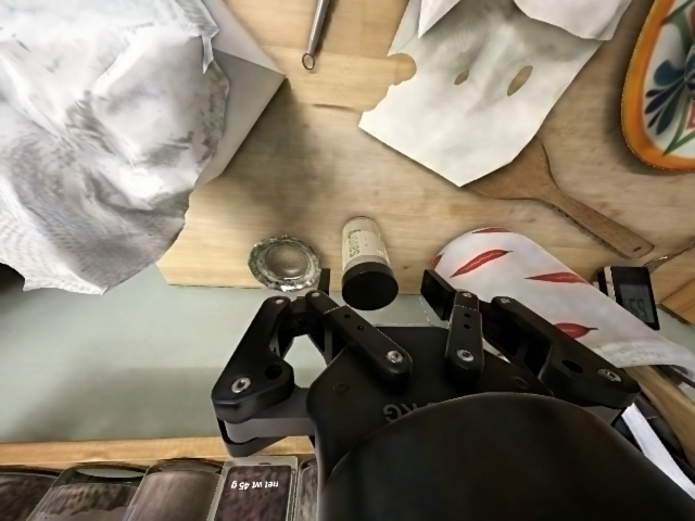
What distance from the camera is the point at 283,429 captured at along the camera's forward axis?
0.07 m

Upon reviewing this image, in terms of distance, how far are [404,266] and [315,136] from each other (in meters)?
0.20

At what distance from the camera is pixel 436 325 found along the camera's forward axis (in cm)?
30.8

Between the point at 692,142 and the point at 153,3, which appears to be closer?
the point at 153,3

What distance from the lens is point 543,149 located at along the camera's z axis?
0.21m

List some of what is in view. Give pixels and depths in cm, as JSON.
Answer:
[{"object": "wooden spice shelf", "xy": [202, 445], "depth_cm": 13.5}, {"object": "dish", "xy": [273, 269], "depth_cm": 28.7}, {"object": "spice bottle", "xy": [369, 240], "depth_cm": 21.0}, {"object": "white crumpled sheet", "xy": [453, 45], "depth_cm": 15.8}]

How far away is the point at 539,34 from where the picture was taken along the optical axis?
0.16 metres

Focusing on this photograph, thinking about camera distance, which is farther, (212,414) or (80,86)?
(212,414)

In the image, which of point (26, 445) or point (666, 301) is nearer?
point (26, 445)

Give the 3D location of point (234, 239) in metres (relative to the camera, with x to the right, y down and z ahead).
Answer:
(-0.146, -0.027, 0.269)

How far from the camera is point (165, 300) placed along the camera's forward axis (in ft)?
1.00

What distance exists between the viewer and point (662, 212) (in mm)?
265

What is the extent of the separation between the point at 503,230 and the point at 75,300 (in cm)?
57.8

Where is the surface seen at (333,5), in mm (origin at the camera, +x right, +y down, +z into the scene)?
(-10, -185, 152)

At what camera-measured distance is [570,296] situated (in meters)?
0.17

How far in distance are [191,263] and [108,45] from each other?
27.8 centimetres

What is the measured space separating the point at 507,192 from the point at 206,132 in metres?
0.28

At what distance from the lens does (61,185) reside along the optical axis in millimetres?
79
